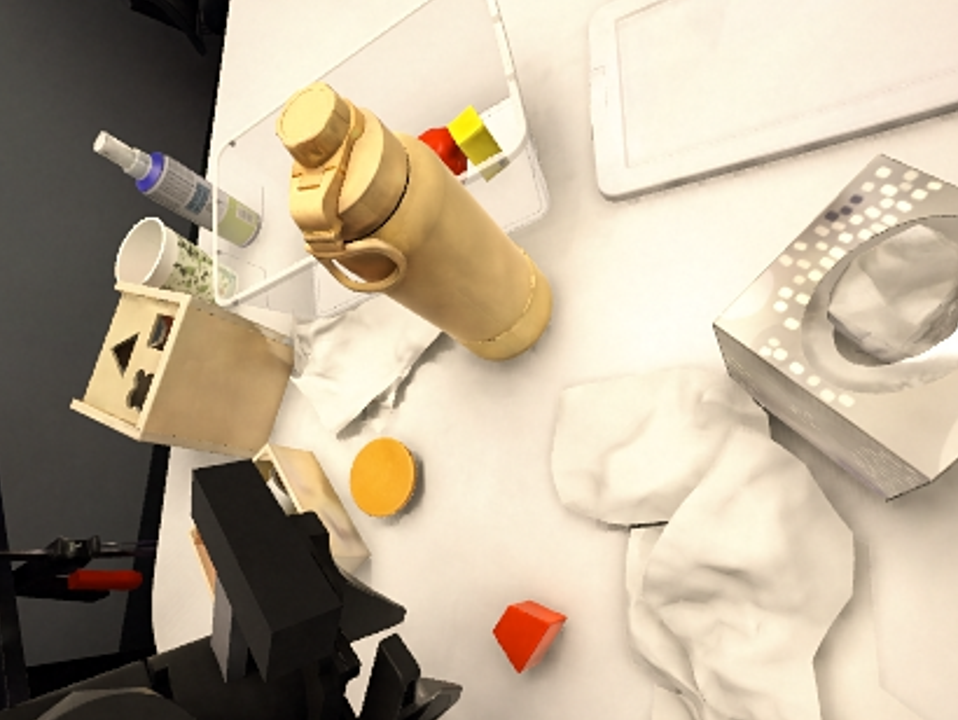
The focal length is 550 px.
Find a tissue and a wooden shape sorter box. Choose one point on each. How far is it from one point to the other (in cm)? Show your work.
Tissue: at (928, 284), depth ≈ 22.5 cm
Wooden shape sorter box: at (218, 396), depth ≈ 54.9 cm
Offset in the image plane ≈ 43.0 cm
Depth offset = 54.9 - 22.5 = 32.4 cm
Straight-line distance = √(offset in the image plane² + depth offset²) = √(43.0² + 32.4²) = 53.8 cm
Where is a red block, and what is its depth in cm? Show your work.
Pixel: (522, 627)
Edge pixels: (508, 658), (541, 605)
Apparent size = √((541 - 508)² + (658 - 605)²) = 62 px
Physical size ≈ 4.5 cm
Distance from the camera = focal length · physical size / apparent size = 550 · 4.5 / 62 = 39.9 cm
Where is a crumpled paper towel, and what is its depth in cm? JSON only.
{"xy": [779, 653], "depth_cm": 31.2}
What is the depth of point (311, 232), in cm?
30.1
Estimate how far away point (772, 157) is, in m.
0.410
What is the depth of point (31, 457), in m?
1.433
